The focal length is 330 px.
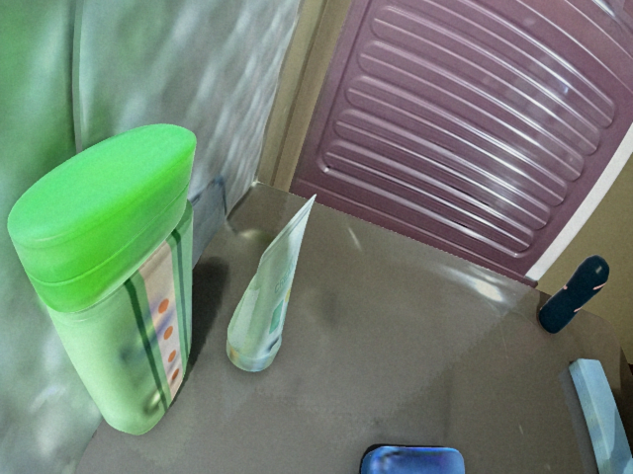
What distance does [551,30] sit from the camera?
250 millimetres

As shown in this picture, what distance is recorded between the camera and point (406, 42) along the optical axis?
0.304m

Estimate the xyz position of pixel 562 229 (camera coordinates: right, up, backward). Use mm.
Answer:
(362, 11, -392)

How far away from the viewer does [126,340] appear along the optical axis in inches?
3.53

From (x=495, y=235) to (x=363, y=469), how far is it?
0.375 m

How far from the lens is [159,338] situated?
11.4 centimetres

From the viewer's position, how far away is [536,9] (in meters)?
0.242

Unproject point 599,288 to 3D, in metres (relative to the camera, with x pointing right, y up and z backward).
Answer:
(0.308, -0.056, -0.261)

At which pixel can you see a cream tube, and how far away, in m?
[275, 280], 0.147 m

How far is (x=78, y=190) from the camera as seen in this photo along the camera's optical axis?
6.5 cm

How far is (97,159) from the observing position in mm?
76

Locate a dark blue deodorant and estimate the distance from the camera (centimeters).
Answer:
(555, 318), 30.1 centimeters

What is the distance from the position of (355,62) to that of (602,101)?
0.319 m

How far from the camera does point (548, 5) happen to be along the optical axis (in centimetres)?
23.4

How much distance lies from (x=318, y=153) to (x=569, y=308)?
358 mm

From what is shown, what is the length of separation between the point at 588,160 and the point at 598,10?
20.0 centimetres

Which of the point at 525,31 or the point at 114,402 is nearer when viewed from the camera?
the point at 114,402

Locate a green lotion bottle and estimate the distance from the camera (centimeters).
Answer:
(138, 378), 10.8 centimeters

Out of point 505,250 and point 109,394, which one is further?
point 505,250

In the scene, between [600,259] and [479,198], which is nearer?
[600,259]

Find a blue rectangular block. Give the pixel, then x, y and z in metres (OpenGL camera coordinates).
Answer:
(603, 406), at (0.308, -0.182, -0.223)
